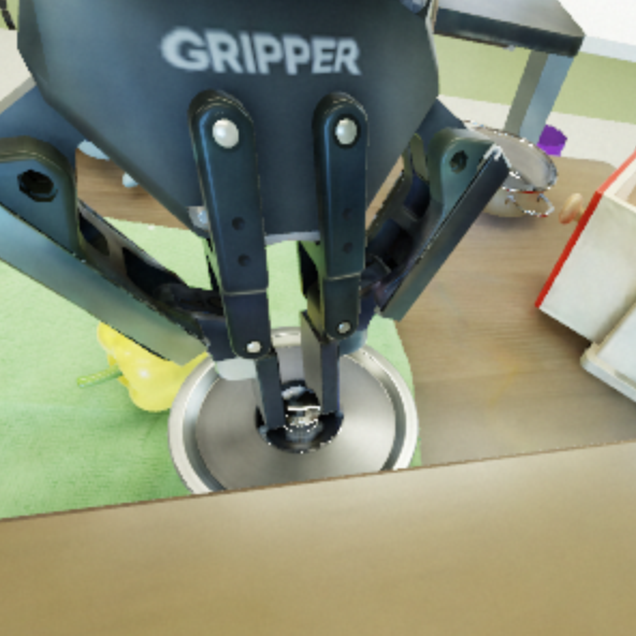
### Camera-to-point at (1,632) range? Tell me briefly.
Looks like 71 millimetres.

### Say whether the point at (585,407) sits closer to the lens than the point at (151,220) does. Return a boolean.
true

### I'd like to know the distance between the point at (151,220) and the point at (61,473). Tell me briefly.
Around 193 millimetres, point to point.

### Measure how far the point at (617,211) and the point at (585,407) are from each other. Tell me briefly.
That's roughly 120 millimetres.

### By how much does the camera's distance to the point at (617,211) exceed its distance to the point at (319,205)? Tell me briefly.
My estimate is 118 millimetres.

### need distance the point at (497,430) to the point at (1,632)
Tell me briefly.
It comes to 234 millimetres.

